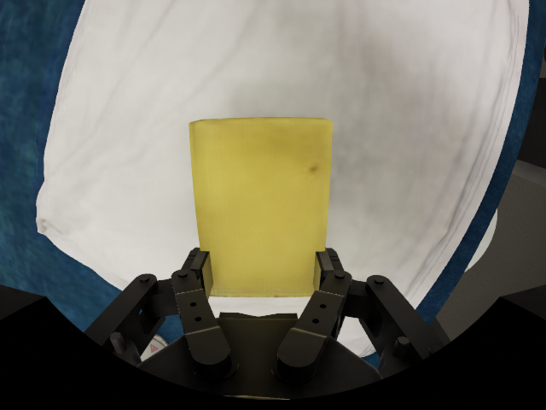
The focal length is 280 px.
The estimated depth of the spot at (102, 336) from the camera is 8.4 cm.
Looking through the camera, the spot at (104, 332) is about 8.6 cm away.
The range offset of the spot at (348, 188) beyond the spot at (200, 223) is 6.3 cm.
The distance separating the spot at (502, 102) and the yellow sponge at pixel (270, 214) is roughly 23.4 cm.
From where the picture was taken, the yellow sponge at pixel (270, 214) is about 14.6 cm away.
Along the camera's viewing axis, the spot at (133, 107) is 19.0 cm out.
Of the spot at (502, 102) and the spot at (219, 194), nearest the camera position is the spot at (219, 194).
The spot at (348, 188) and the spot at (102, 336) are 18.5 cm apart.
